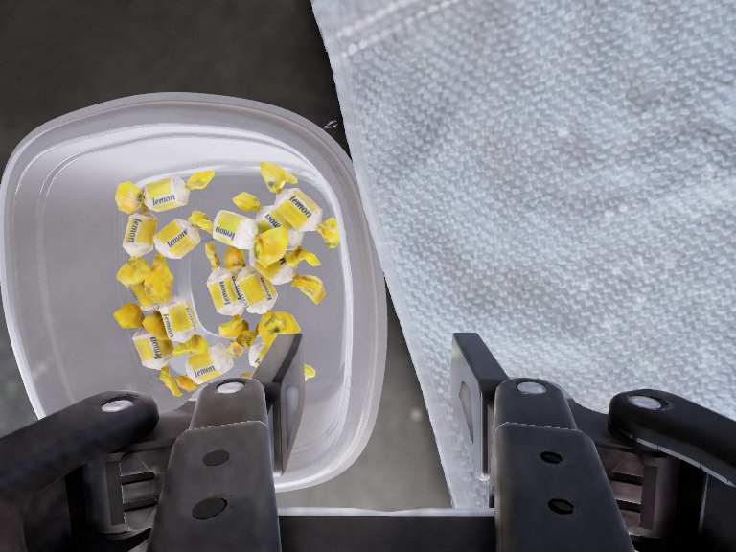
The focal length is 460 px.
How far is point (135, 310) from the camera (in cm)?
25.4
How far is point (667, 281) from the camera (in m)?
0.202
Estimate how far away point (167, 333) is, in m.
0.250
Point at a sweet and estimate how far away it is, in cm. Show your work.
Position in the image: (302, 211)
Edges: (259, 166), (336, 246)
Size in the image = sqrt((336 - 259)^2 + (246 - 166)^2) = 111 px
Physical size: about 5.4 cm
Depth = focal length * physical size / size in the image = 460 * 5.4 / 111 = 22.4 cm
